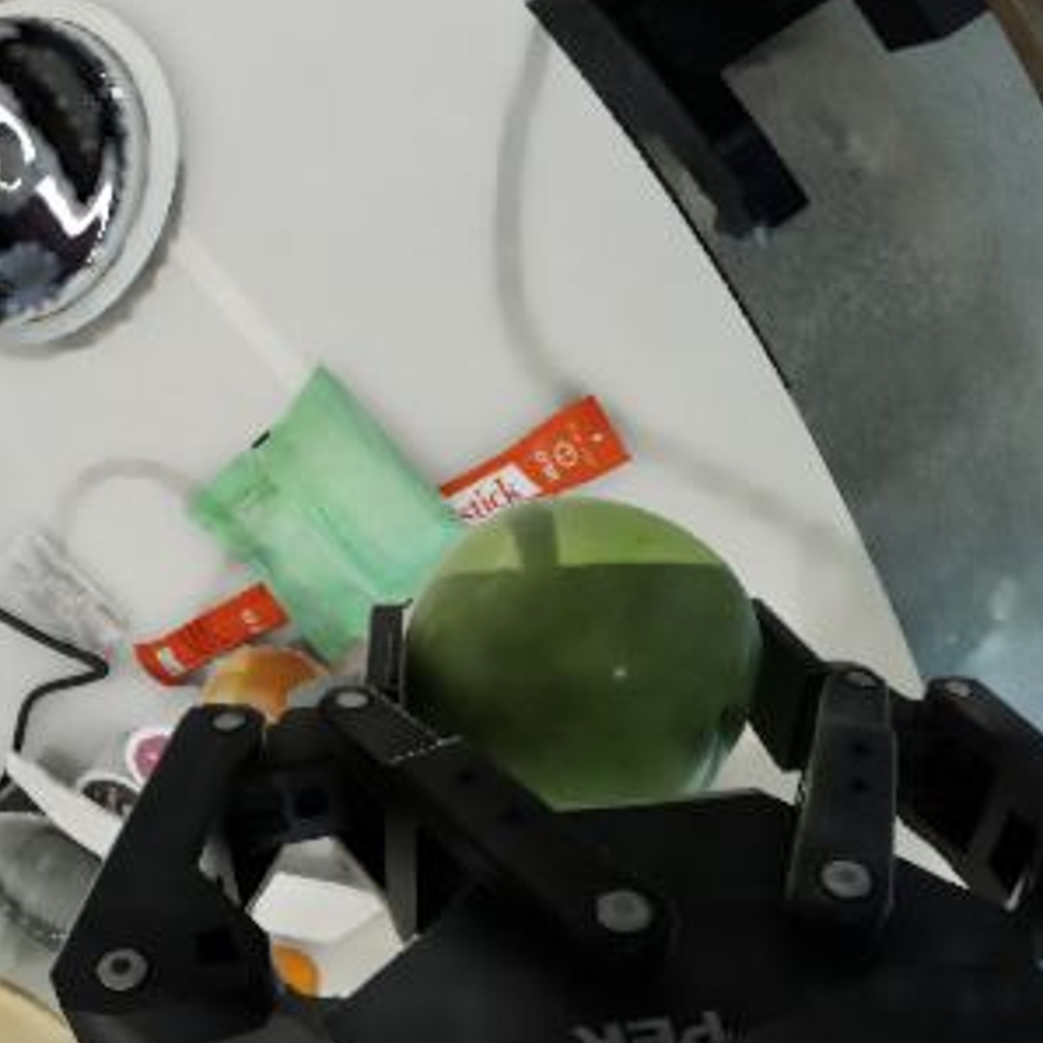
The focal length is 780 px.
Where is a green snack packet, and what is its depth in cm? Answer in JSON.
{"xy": [337, 477], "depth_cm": 31.5}
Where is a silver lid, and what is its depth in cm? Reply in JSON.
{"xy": [50, 145], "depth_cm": 23.5}
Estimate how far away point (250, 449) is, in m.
0.33
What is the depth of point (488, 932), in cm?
7.6
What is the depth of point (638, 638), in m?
0.12
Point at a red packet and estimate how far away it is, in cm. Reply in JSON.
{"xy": [537, 460], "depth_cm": 31.5}
